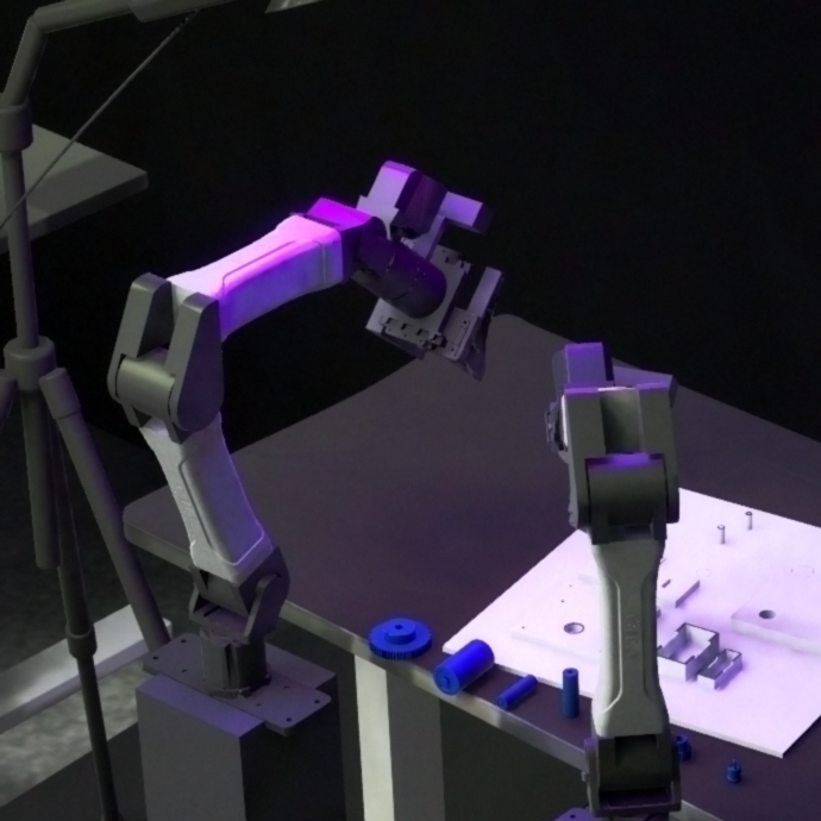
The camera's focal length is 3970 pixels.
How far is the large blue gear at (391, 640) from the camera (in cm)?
397.0
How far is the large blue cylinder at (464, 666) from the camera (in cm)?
397.0
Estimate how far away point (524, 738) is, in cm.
383.5
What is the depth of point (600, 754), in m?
3.545
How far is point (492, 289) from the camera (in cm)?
391.8
